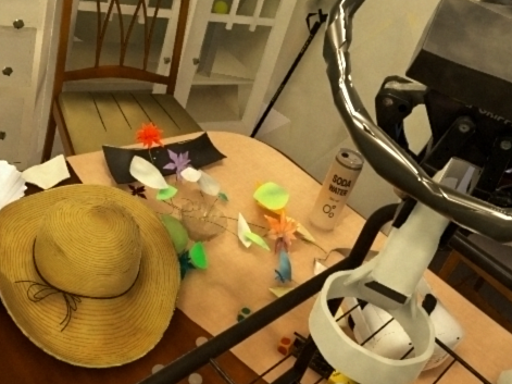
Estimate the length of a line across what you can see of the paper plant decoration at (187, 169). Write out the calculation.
True size ~ 11.4 cm
Edges: (169, 155), (217, 193)
Apparent size = sqrt((217 - 169)**2 + (193 - 155)**2) = 61 px
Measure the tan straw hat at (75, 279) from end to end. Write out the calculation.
True size ~ 24.9 cm
Edges: (1, 298), (176, 254)
Apparent size = sqrt((176 - 1)**2 + (298 - 254)**2) = 180 px
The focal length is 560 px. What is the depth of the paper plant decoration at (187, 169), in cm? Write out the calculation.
Distance = focal length * true size / apparent size = 560 * 11.4 / 61 = 104.7 cm
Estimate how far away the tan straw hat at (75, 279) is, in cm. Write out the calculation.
Distance = focal length * true size / apparent size = 560 * 24.9 / 180 = 77.5 cm
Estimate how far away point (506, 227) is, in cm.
15.0
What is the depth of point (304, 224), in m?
1.14
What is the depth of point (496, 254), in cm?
189.3
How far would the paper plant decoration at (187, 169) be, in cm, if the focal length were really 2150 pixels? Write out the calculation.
Distance = focal length * true size / apparent size = 2150 * 11.4 / 61 = 401.8 cm
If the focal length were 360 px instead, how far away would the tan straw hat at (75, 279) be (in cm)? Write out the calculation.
Distance = focal length * true size / apparent size = 360 * 24.9 / 180 = 49.8 cm
